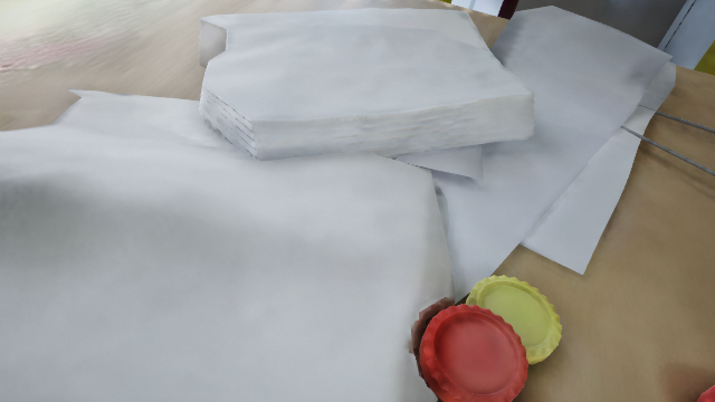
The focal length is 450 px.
I'd like the distance from the camera to the red disc located at (x=491, y=345). [mm]

140 mm

Need depth of point (x=265, y=334) from the camera. [mm]

132 mm

Find the distance between point (x=238, y=182) and the camera. [mm]

163 mm

